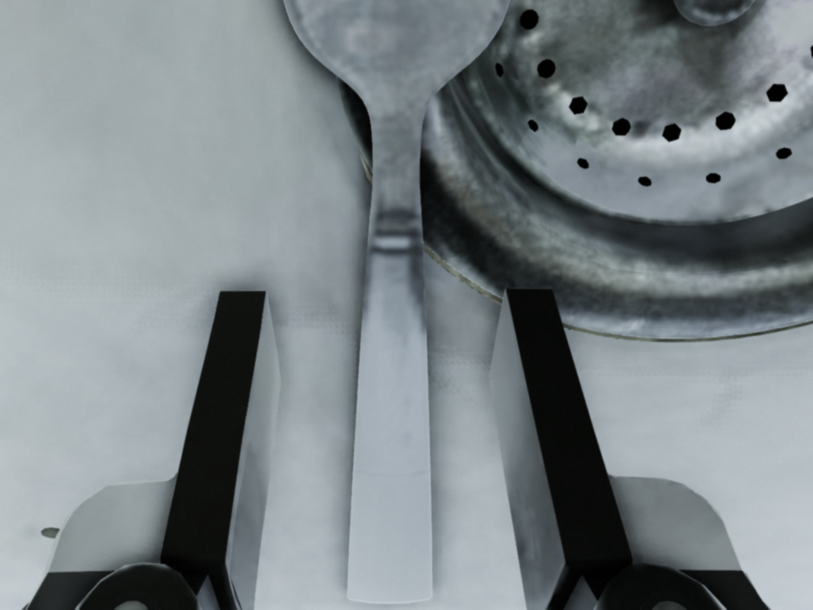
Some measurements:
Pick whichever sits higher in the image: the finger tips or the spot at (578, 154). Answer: The spot at (578, 154)
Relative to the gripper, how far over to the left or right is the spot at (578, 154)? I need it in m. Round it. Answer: Right by 0.04 meters
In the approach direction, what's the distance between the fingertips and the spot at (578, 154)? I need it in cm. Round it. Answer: Approx. 4 centimeters
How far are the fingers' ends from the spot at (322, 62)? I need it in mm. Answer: Approx. 43 millimeters
